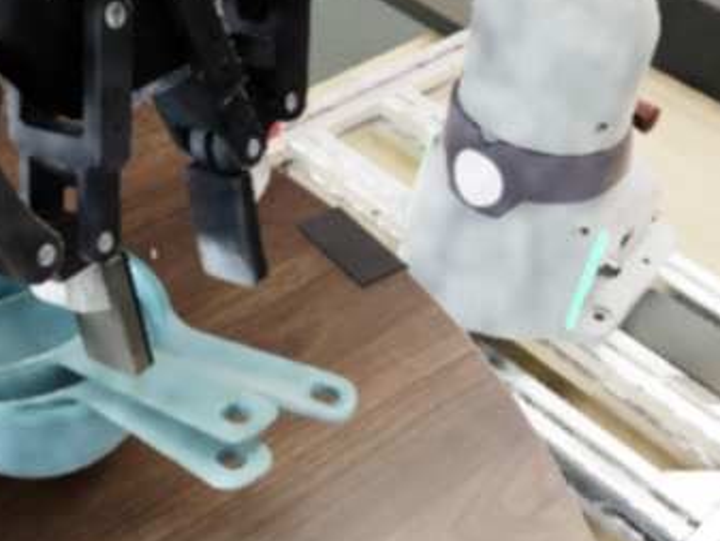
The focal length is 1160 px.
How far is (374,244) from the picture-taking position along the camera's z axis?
0.540m

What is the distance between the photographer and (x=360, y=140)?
1.029 m

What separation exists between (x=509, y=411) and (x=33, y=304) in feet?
0.640

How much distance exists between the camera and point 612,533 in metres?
0.743

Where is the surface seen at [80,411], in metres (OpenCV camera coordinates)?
(-0.091, 0.046, 0.373)

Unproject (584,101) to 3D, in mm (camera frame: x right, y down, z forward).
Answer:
(130, -98, 676)

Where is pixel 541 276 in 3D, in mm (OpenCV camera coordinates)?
(118, 4, 754)

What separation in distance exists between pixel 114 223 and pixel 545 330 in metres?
0.523

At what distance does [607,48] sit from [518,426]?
0.901 ft

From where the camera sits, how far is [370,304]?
0.512 m

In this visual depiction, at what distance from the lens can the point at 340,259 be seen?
52.9 centimetres

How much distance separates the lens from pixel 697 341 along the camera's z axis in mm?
836

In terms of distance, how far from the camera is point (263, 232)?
539 mm

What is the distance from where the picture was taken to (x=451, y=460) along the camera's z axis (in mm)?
453

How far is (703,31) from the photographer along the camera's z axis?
3.694 feet

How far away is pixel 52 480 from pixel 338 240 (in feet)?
0.595
